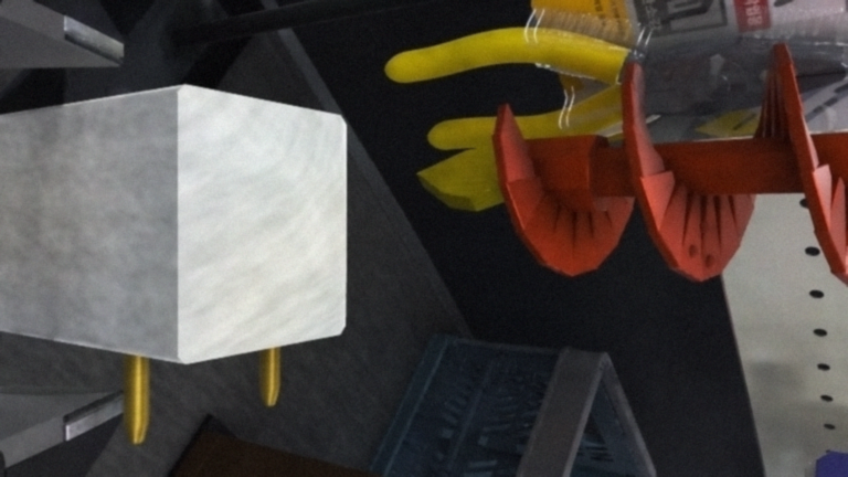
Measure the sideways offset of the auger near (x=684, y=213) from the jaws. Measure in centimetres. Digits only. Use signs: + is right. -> +14.4
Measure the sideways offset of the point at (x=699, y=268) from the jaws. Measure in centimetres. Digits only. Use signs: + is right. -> +14.9
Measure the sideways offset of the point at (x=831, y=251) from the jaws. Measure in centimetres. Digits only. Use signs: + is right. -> +17.0
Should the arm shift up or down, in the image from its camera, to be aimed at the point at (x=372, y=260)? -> down
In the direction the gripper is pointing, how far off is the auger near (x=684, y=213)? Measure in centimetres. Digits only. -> 5.2
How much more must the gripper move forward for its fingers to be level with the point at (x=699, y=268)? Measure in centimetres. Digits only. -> 5.5
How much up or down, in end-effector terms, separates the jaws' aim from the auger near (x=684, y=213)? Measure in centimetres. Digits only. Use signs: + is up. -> +0.4
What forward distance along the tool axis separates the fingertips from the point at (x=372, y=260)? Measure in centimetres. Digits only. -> 38.7
